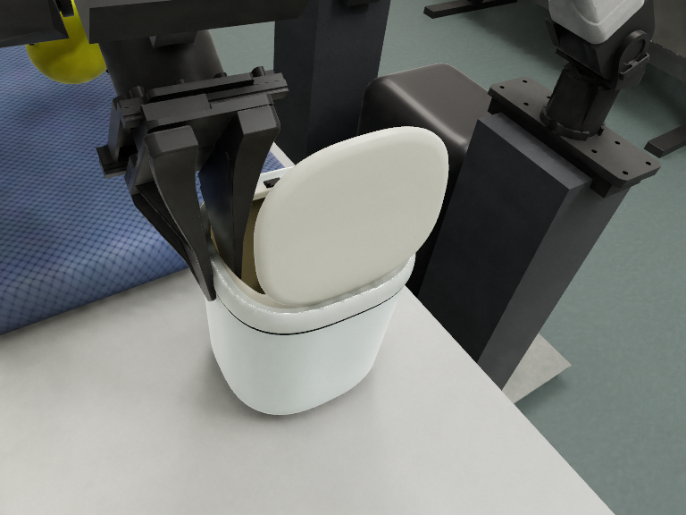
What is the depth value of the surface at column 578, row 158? 57.5 cm
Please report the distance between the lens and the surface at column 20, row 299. 40.7 cm
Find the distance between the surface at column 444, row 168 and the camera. 28.4 cm
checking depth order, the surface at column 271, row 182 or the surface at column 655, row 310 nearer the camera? The surface at column 271, row 182
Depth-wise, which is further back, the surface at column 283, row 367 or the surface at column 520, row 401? The surface at column 520, row 401
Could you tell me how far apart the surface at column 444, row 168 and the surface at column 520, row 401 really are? 108.9 cm
